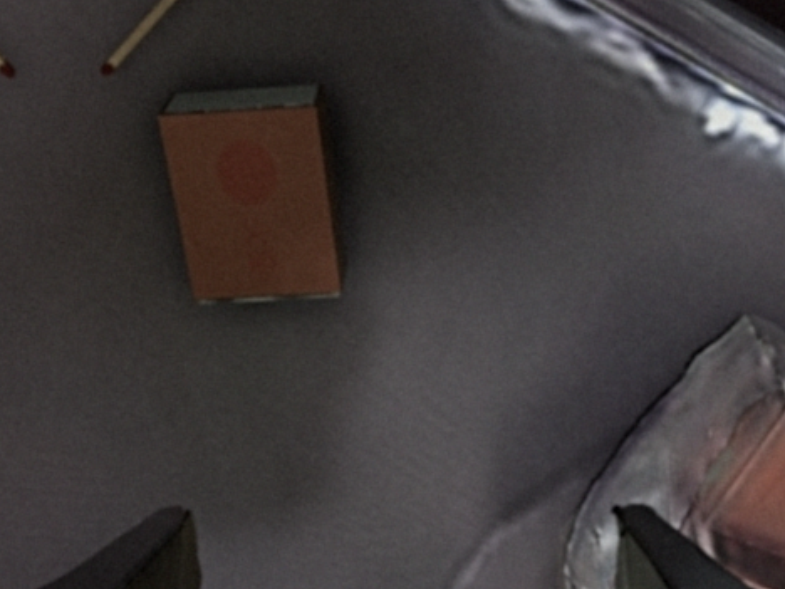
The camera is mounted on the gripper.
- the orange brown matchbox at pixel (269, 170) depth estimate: 0.265 meters.
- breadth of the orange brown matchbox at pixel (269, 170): 0.037 meters.
